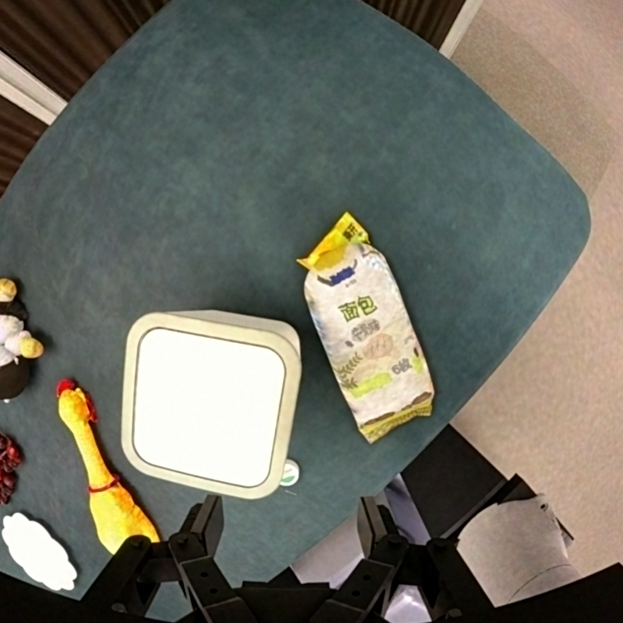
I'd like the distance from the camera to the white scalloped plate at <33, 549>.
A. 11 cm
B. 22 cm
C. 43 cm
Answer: C.
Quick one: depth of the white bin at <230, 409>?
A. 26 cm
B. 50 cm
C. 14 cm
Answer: A.
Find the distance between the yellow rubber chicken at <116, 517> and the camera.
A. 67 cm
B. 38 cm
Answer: B.
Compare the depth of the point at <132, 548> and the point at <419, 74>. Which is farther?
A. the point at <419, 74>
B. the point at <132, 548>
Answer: A.
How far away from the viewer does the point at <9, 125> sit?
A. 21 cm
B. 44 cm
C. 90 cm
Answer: B.
